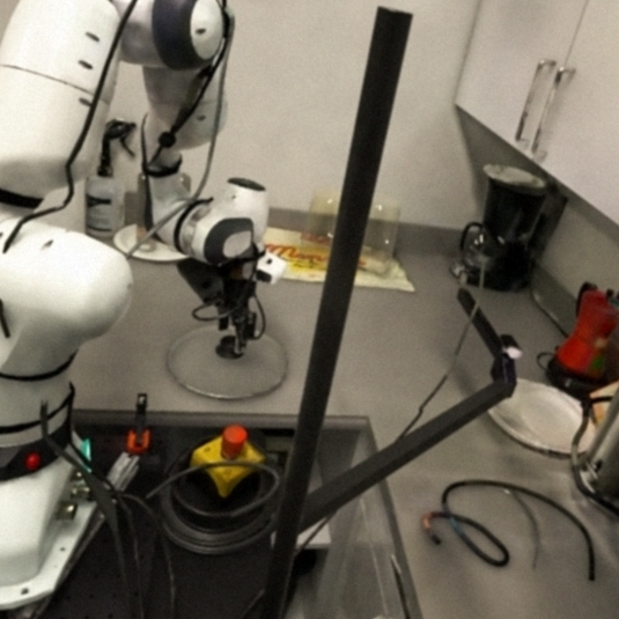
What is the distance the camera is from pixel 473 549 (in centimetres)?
92.6

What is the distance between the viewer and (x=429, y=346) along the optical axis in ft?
4.646

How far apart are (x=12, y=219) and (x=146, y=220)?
0.409 m

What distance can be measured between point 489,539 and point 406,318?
0.661 m

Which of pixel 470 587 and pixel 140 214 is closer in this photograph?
pixel 470 587

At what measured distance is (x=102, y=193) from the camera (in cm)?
155.8

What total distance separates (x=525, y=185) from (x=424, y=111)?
1.190 feet

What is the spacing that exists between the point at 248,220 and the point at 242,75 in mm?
712

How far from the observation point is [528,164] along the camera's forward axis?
175.0 cm

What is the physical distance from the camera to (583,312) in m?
1.274

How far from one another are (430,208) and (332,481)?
4.294ft

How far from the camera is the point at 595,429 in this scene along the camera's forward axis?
1.205 m

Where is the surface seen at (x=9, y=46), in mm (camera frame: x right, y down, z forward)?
(-285, -252, 569)

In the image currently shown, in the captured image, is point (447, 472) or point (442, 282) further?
point (442, 282)

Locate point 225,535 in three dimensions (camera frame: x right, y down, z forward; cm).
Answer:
(-11.4, 30.9, 83.5)

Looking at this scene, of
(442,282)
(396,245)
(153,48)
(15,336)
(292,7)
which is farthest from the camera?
(396,245)

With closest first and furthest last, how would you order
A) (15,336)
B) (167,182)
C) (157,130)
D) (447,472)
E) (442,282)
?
1. (15,336)
2. (157,130)
3. (167,182)
4. (447,472)
5. (442,282)

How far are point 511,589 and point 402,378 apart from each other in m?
0.497

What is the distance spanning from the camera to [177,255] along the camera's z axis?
160.5 centimetres

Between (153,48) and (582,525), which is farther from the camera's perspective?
(582,525)

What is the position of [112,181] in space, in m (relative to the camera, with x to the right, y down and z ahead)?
(-0.518, -0.343, 1.573)

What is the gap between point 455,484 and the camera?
3.392ft

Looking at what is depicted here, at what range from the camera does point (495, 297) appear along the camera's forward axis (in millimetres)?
1694
